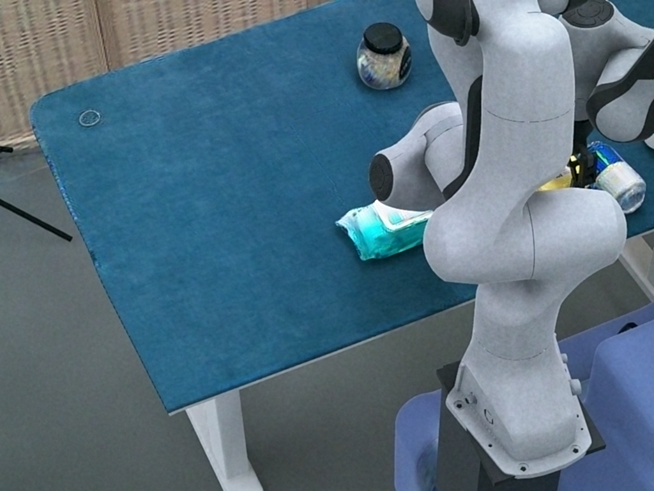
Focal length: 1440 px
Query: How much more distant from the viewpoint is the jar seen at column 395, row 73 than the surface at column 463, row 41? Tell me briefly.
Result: Around 0.77 m, I think.
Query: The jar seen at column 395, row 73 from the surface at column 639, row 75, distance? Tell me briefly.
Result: About 0.63 m.
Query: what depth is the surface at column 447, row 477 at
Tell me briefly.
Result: Approximately 2.28 m.
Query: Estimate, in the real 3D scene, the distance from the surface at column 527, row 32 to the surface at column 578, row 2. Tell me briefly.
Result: Approximately 0.11 m.
